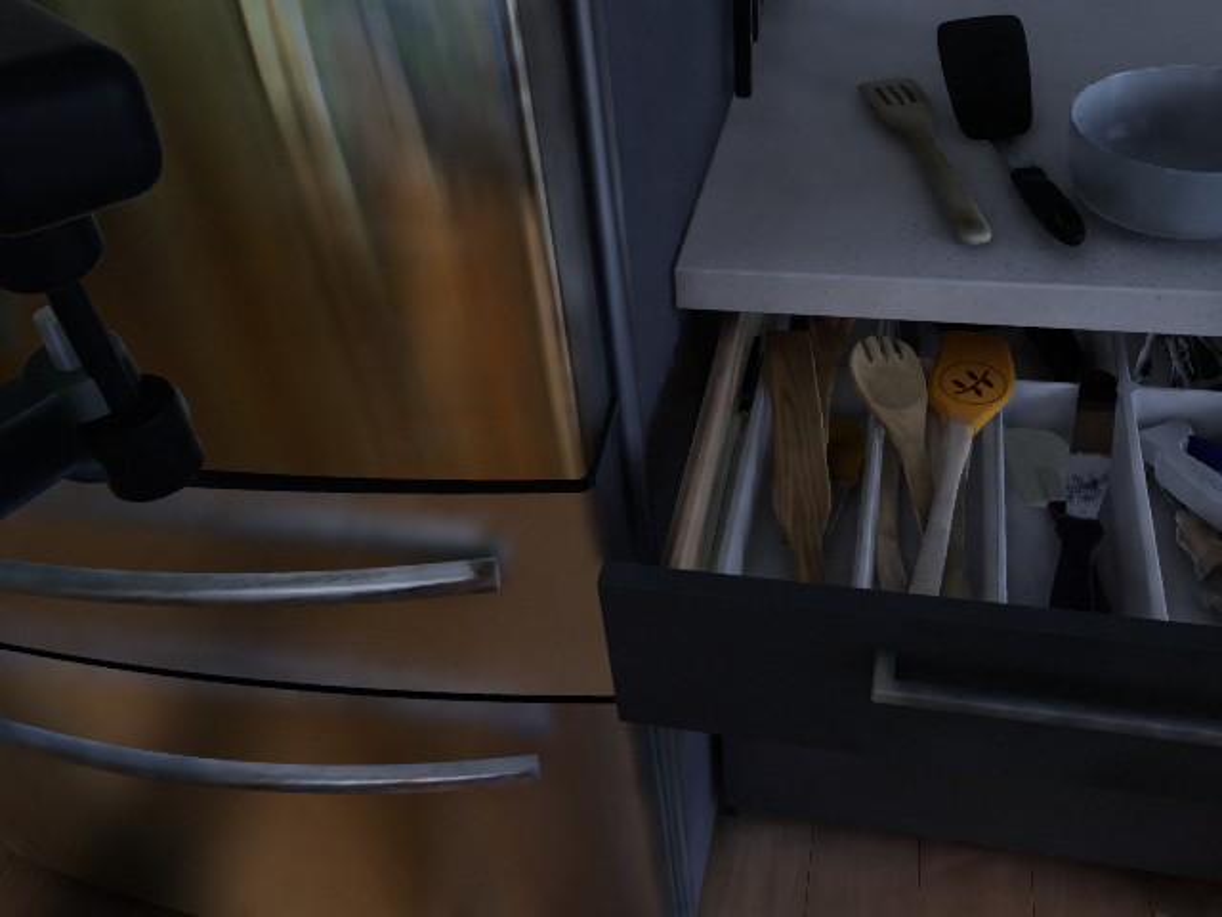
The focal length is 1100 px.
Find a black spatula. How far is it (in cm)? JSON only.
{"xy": [999, 73], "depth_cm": 96.6}
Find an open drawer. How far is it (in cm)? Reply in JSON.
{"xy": [778, 663], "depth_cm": 70.0}
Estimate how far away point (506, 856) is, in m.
1.114
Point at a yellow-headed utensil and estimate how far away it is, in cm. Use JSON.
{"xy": [972, 363], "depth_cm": 88.5}
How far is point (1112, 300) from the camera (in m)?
0.790
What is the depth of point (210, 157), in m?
0.601
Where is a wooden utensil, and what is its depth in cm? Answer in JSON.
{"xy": [804, 507], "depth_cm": 82.4}
